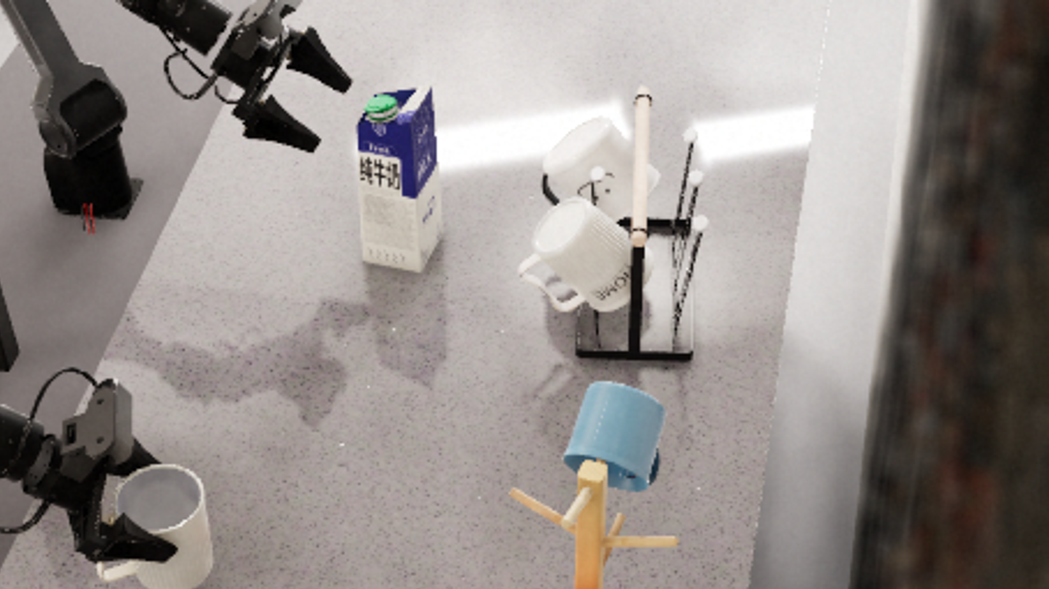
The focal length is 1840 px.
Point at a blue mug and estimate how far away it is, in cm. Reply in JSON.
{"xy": [636, 414], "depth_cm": 147.6}
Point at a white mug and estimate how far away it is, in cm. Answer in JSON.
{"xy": [588, 245], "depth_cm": 185.1}
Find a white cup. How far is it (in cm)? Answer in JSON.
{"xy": [155, 490], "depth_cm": 170.4}
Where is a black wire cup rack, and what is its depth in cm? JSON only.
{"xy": [643, 118], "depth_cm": 194.5}
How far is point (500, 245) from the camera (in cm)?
208.7
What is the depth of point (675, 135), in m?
2.217
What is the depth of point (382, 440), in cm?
188.3
